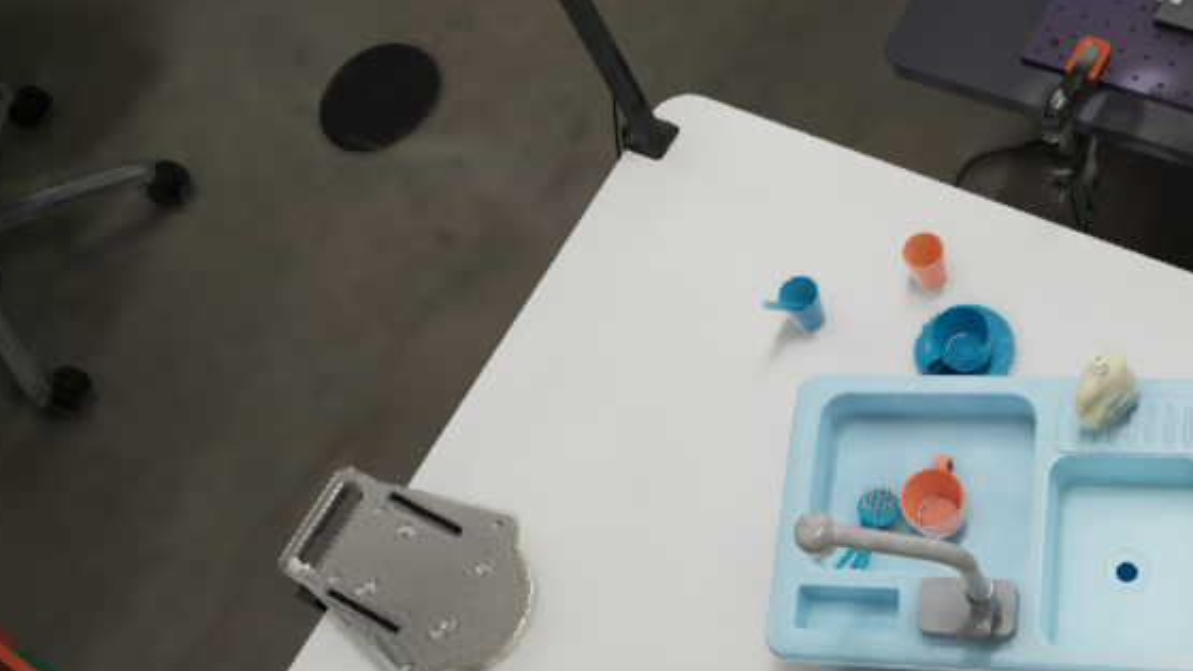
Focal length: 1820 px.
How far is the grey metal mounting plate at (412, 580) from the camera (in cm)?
173.8
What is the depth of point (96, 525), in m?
2.744
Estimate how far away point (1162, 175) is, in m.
2.317
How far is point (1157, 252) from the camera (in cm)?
226.7
